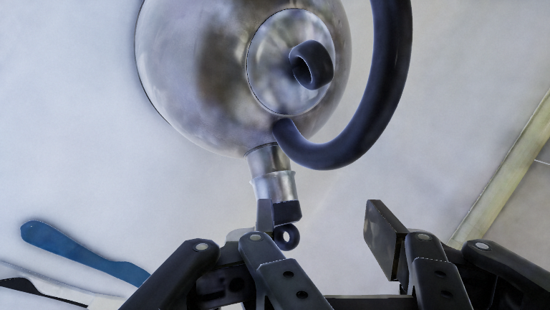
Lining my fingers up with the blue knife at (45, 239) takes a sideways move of 23.3 cm left.
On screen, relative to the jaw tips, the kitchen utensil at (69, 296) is lower.
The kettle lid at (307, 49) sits 10.9 cm from the gripper's fingertips.
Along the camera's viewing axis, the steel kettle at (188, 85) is 24.2 cm out.
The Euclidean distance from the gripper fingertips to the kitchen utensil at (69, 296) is 31.6 cm.
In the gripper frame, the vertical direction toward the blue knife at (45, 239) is down.
